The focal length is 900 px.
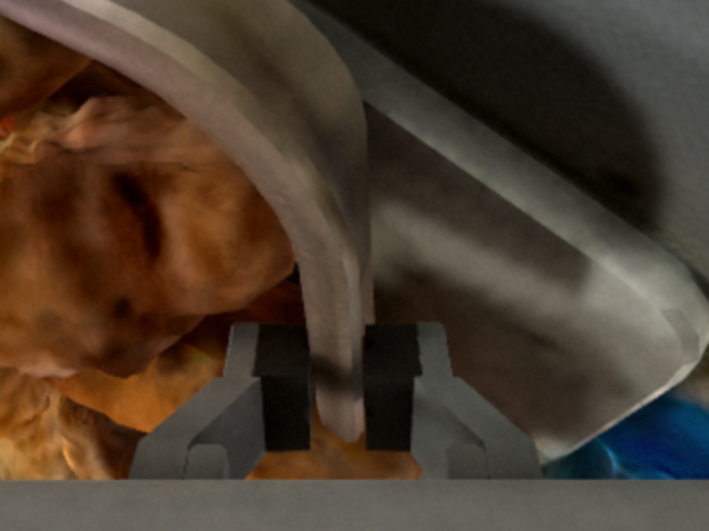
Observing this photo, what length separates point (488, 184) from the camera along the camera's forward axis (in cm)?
17.2

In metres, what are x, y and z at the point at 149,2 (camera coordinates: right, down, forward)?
(-0.031, -0.040, 0.137)

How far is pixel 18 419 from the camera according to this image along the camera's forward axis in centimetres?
21.8

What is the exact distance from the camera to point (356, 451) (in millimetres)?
186

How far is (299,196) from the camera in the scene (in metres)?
0.121

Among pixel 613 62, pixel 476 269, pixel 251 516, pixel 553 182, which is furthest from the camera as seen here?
pixel 476 269

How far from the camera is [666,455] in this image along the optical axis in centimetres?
23.5

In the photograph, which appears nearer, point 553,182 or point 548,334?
point 553,182

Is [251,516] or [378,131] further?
[378,131]

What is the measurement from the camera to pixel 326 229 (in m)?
0.125

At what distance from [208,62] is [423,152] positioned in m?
0.068

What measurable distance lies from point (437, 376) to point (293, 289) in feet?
0.249

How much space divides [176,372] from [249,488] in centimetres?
6.8

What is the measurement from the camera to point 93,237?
0.155 m

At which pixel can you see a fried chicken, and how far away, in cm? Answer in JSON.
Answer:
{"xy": [117, 231], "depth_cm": 15.1}

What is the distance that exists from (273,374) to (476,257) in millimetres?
58

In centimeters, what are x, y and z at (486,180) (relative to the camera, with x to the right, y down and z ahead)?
(2.5, -1.6, 17.2)

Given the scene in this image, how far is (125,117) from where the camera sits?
0.158m
